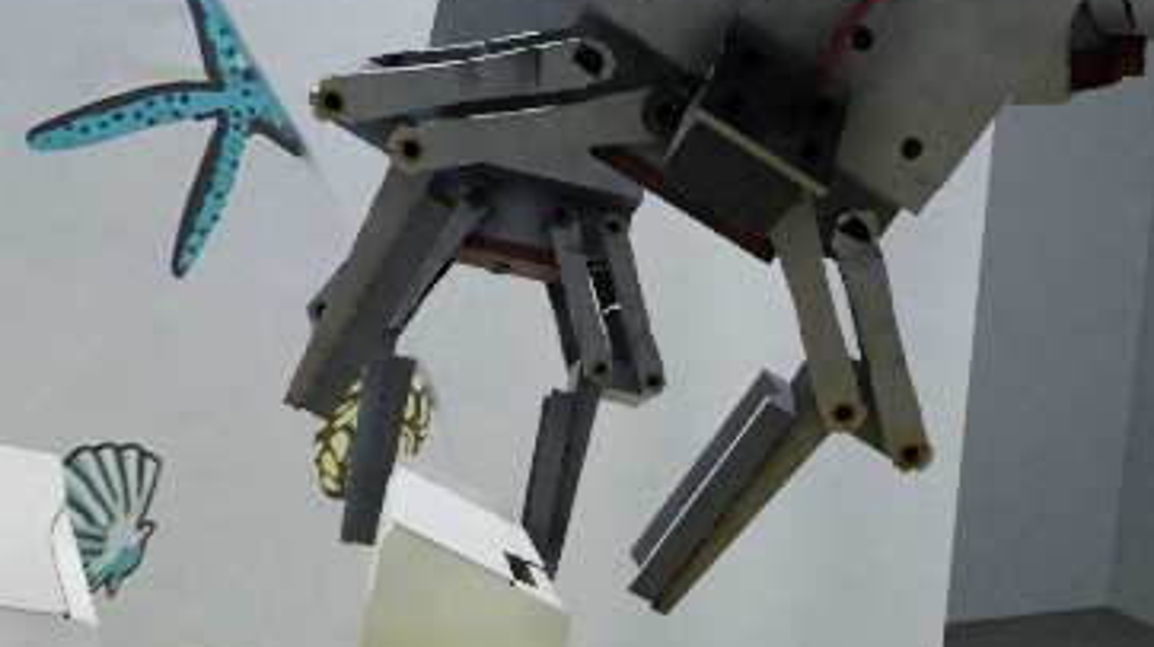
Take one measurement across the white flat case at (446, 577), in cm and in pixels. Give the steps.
Physical size ≈ 4.8 cm
Endpoints: (369, 565), (557, 595)
Apparent size = √((557 - 369)² + (595 - 565)²) = 190 px
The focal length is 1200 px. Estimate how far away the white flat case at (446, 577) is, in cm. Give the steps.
Distance from the camera = focal length × physical size / apparent size = 1200 × 4.8 / 190 = 30.3 cm
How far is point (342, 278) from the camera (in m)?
0.27
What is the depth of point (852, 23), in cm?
22.4
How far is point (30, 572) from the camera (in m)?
0.27
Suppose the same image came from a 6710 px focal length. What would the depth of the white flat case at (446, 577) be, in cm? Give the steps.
Distance from the camera = focal length × physical size / apparent size = 6710 × 4.8 / 190 = 169.5 cm
